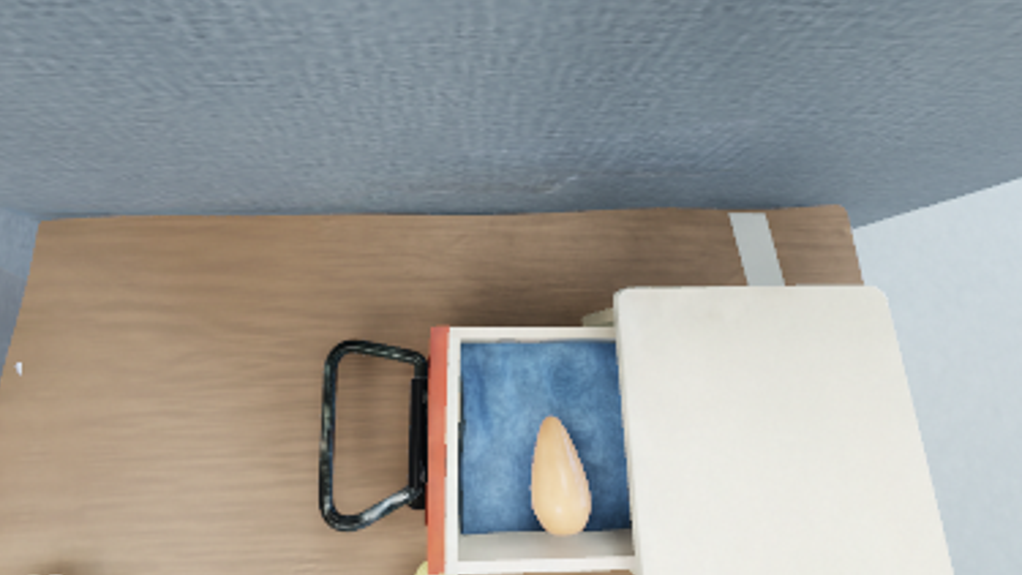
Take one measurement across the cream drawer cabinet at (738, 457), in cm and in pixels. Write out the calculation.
Actual size ≈ 15.2 cm
Endpoints: (630, 478), (918, 424)
Size in pixels = √((918 − 630)² + (478 − 424)²) = 293 px
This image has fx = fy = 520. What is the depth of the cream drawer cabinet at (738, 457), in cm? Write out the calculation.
Distance from the camera = focal length × actual size / size in pixels = 520 × 15.2 / 293 = 27.0 cm
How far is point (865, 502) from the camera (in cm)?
25.3
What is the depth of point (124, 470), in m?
0.325
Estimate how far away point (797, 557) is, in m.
0.244
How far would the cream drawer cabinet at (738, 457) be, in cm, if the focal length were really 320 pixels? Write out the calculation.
Distance from the camera = focal length × actual size / size in pixels = 320 × 15.2 / 293 = 16.6 cm
